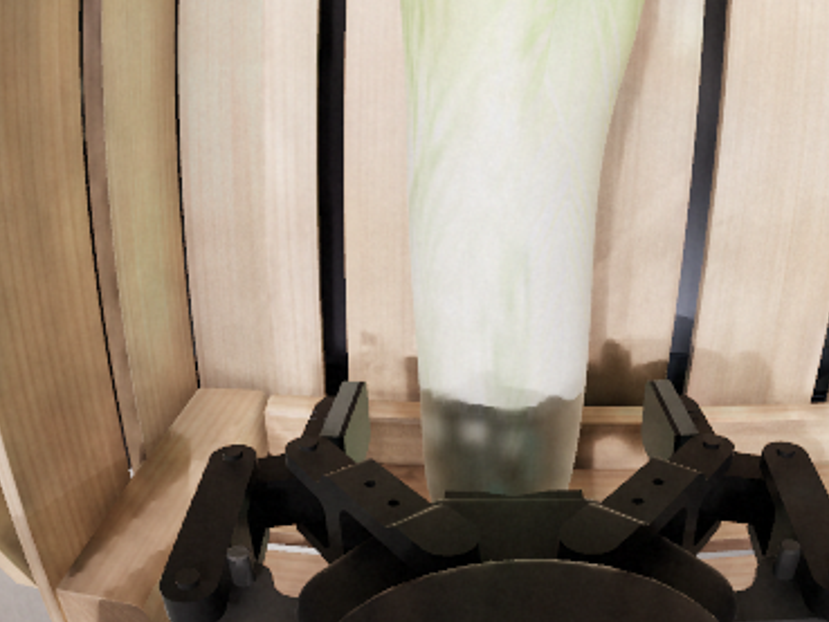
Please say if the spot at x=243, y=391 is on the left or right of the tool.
left
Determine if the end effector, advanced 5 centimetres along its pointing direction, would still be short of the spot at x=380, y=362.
yes
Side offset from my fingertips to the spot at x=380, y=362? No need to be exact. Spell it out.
five centimetres to the left
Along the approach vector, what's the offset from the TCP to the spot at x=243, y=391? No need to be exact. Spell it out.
seven centimetres
